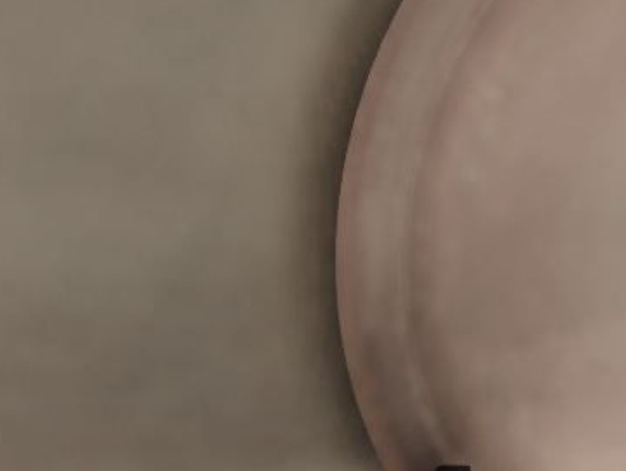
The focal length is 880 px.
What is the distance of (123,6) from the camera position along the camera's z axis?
0.506ft

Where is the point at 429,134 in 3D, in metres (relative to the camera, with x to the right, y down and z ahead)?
(0.021, -0.018, 0.160)

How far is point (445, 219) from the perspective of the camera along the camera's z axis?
0.170m

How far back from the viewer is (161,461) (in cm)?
16.5

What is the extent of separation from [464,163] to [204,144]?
50 mm

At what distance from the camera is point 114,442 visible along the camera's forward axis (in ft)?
0.531

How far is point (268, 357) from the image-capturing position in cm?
16.8

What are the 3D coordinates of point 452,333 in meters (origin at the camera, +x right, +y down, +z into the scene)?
(0.028, 0.019, 0.173)

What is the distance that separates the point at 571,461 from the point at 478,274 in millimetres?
49

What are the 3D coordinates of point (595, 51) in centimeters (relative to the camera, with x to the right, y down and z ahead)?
(5.6, -3.7, 17.6)

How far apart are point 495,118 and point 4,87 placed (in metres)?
0.088

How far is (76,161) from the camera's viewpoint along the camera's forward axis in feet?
0.508

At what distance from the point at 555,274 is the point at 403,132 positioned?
5.0 cm

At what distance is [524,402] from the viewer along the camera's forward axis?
0.181 m

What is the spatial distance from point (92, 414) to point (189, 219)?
1.55 inches

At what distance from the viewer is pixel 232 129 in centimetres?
16.1

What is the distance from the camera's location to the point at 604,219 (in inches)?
7.12

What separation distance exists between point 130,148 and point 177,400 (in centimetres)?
4.7
